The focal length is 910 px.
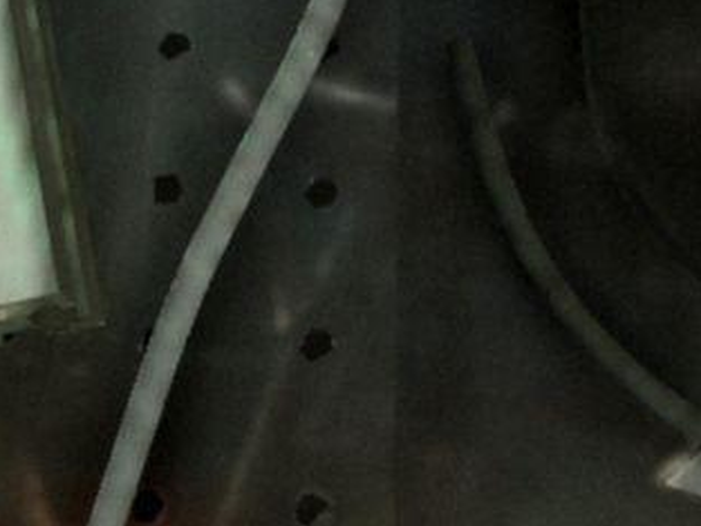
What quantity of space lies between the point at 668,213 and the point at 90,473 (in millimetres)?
103

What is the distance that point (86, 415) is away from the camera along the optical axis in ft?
0.456

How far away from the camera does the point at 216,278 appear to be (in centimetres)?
14.5

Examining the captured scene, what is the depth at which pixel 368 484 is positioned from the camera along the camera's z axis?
13.8cm

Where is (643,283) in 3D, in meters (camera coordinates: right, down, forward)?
(0.051, 0.004, 0.160)

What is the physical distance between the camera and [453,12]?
0.171m

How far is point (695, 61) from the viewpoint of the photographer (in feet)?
0.530

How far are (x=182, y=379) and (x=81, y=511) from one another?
25mm

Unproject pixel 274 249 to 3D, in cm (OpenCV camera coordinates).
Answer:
(-1.2, -0.2, 14.6)

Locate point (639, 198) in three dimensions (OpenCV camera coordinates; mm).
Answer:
(49, -11, 157)

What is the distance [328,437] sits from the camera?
14.0 cm

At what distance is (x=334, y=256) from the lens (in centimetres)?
14.6

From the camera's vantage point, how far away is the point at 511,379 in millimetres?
155

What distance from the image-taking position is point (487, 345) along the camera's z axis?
15.6 centimetres

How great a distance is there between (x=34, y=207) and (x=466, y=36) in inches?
3.28

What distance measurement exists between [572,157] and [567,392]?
0.042 metres

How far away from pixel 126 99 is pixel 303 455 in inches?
2.59
